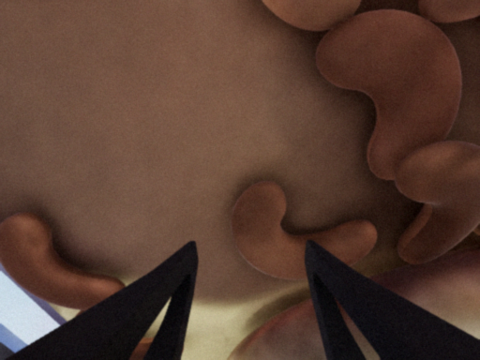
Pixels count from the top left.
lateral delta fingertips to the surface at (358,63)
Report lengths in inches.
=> My estimate is 1.7in right.
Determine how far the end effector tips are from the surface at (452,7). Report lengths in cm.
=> That's about 12.6cm.
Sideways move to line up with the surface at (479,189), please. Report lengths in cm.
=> Should be 10.4cm right.
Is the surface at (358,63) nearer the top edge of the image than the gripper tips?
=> Yes.
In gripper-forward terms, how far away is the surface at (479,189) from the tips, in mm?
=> 6mm more.
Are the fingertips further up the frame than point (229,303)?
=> Yes.
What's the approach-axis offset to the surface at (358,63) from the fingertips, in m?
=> Approx. 0.017m.
